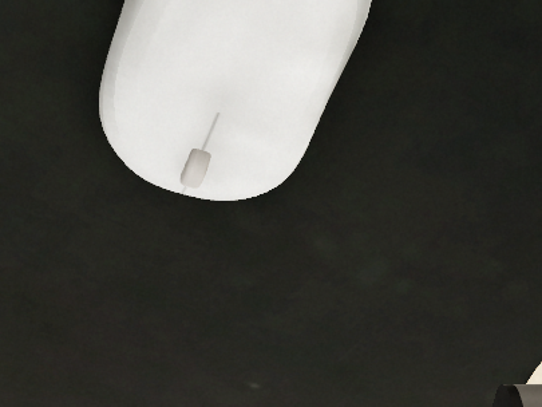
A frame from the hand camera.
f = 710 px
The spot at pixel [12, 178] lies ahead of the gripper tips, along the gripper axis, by 113 millimeters.
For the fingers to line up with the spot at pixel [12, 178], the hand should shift 85 millimeters left.
